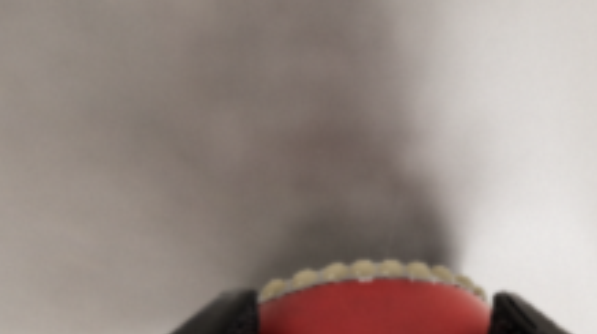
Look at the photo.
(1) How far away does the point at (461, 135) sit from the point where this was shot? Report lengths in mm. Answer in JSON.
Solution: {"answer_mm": 117}
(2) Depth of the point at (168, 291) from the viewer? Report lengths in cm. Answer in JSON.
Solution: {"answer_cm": 17.4}
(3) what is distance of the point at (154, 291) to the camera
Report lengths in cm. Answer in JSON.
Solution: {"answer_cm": 17.4}
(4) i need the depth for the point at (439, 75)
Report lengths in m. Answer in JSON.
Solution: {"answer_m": 0.104}
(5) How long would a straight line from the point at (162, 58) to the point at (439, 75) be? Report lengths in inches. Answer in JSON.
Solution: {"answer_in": 2.5}
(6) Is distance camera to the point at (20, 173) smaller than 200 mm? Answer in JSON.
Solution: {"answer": true}
